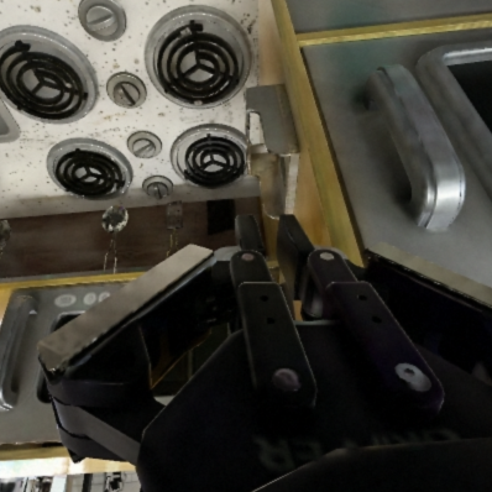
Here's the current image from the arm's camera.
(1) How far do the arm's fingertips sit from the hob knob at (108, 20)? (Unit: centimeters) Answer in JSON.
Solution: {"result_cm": 37.5}
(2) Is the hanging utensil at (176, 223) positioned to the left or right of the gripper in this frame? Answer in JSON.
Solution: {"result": "left"}
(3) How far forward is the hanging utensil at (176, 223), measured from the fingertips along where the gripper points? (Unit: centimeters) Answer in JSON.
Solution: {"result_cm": 40.7}
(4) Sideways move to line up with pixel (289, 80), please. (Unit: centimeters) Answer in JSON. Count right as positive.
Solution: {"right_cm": 3.4}
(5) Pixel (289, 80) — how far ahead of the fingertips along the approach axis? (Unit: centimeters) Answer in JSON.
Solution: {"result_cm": 12.4}
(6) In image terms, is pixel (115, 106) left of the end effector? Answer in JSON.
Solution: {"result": true}
